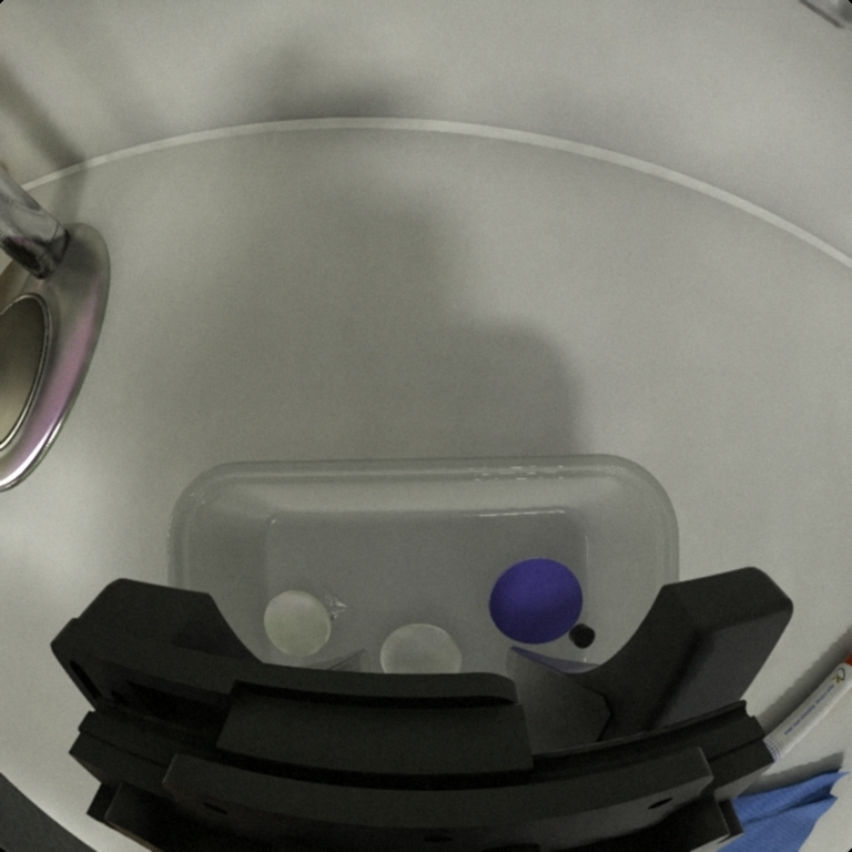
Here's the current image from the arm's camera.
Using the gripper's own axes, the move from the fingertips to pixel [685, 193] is 16.8 centimetres to the right, 21.1 centimetres up and 14.5 centimetres forward.
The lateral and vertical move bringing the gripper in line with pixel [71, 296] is 25.3 centimetres to the left and 15.0 centimetres up.
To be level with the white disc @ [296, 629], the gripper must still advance 1.2 centimetres.
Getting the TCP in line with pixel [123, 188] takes 24.5 centimetres to the left and 23.5 centimetres up.
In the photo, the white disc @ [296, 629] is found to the left of the gripper.
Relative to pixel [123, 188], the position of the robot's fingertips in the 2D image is lower.
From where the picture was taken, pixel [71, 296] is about 20.3 centimetres away.
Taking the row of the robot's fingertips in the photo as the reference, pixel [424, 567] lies above it.
